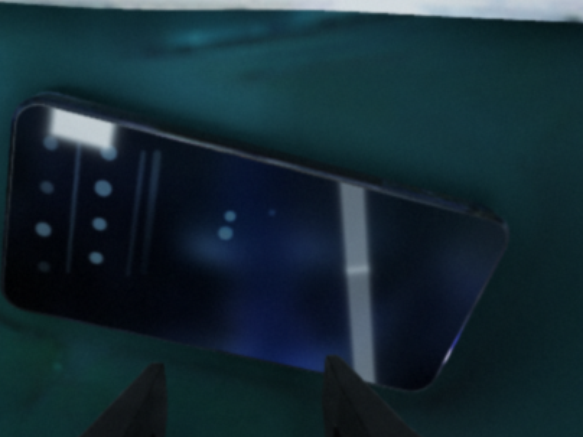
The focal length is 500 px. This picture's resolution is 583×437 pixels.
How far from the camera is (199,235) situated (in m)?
0.162

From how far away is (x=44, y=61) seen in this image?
14.8cm

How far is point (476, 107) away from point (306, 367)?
0.354 feet

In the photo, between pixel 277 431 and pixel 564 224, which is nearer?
pixel 564 224

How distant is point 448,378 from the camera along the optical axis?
21.0 centimetres

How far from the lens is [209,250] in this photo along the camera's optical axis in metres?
0.164

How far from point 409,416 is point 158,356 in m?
0.110

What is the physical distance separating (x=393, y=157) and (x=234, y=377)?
4.24 inches

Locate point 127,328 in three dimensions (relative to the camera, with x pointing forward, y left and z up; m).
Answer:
(0.175, 0.059, -0.039)

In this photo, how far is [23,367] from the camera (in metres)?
0.194

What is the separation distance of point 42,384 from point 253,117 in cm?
14.0

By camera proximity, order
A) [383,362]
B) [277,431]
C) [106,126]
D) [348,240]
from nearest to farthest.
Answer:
1. [106,126]
2. [348,240]
3. [383,362]
4. [277,431]

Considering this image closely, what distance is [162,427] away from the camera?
10.6 centimetres

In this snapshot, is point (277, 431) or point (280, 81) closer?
point (280, 81)

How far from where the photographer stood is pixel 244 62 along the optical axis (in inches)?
6.03

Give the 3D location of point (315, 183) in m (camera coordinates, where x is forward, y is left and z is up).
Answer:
(0.158, -0.007, 0.011)

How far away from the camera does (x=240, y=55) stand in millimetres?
152
